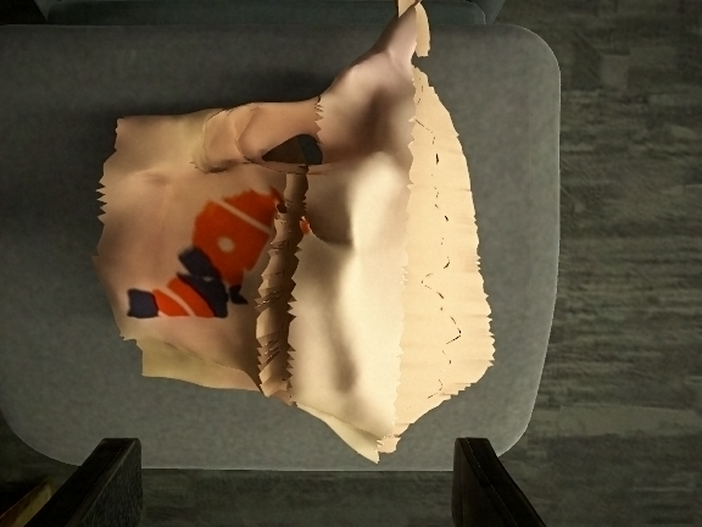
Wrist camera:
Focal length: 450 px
Input: Which one is farther, camera-wise: the spot at pixel <425, 483> or the peach shirt at <365, 354>?
Output: the spot at pixel <425, 483>
Input: The spot at pixel <680, 104> — depth, in metres?
Output: approximately 0.916 m
Input: Determine whether the spot at pixel <691, 231> is positioned at a distance of less than 2.3 m from the camera. Write 1 for yes and 0 for no.
Output: 1
Input: Depth estimate for the spot at pixel <336, 336>, please. Answer in metres.
Output: approximately 0.194 m
Input: Need depth of the spot at pixel <141, 145> from the camera. Answer in metres.
Output: approximately 0.231 m
Input: Depth of the spot at pixel <56, 433> from the viewer, in metres?
Output: approximately 0.403 m
